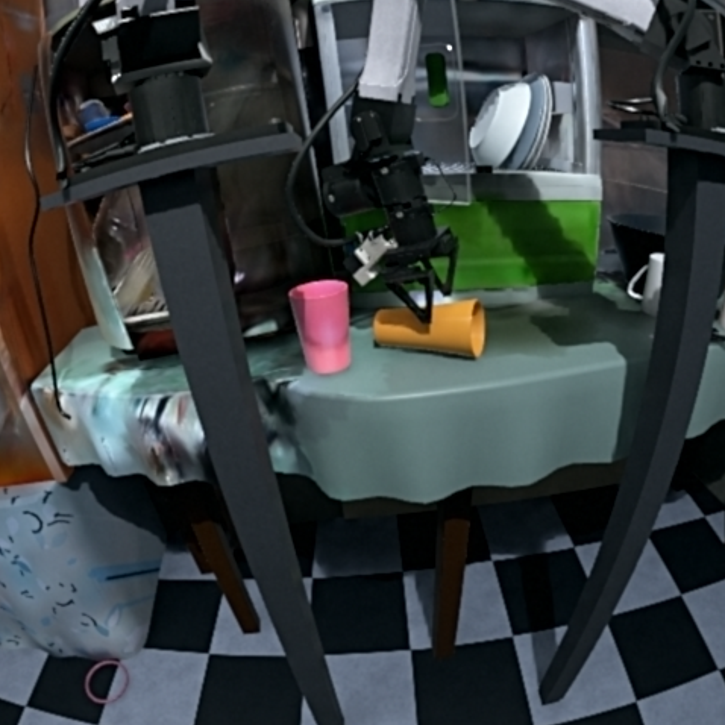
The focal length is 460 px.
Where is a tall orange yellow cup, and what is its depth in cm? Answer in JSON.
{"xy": [445, 332], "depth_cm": 58.1}
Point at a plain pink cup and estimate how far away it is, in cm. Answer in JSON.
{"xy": [329, 326], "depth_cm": 57.7}
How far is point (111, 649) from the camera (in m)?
1.085
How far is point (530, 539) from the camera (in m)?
1.328
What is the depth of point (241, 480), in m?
0.486
